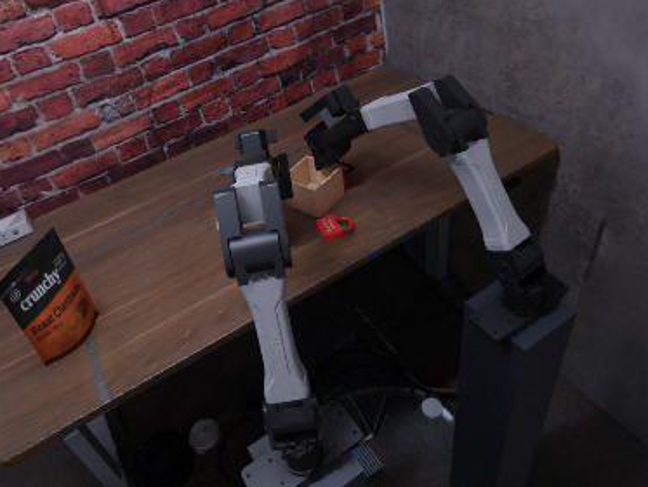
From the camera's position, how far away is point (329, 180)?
1253 mm

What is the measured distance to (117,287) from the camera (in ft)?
3.883

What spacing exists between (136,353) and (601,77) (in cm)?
121.7

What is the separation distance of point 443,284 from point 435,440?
2.100ft

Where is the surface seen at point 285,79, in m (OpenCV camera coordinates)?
(-0.133, -0.559, 1.648)

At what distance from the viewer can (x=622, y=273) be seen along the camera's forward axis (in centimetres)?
144.8

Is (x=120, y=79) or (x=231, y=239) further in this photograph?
(x=120, y=79)

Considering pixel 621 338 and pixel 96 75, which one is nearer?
pixel 96 75

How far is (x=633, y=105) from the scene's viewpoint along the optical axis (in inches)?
46.59

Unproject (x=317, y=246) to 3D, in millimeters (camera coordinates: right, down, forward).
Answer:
(-21, 1, 1212)

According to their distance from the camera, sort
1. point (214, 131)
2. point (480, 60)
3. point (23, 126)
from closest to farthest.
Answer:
point (23, 126)
point (480, 60)
point (214, 131)

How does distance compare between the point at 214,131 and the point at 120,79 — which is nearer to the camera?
the point at 120,79

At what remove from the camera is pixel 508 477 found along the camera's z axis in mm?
1394

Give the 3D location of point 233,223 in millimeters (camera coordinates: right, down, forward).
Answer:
(-125, -29, 677)

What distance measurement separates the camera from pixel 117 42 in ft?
4.165

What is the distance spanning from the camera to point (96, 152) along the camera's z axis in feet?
4.649

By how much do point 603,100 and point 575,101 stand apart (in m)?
0.071

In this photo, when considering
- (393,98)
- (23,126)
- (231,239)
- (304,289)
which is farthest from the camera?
(23,126)

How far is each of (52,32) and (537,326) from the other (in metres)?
1.293

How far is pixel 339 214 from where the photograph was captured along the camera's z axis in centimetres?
128.3

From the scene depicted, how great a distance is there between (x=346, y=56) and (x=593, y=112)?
2.686 ft

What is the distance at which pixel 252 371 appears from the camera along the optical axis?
78.88 inches

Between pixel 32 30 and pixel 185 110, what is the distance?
48.2cm
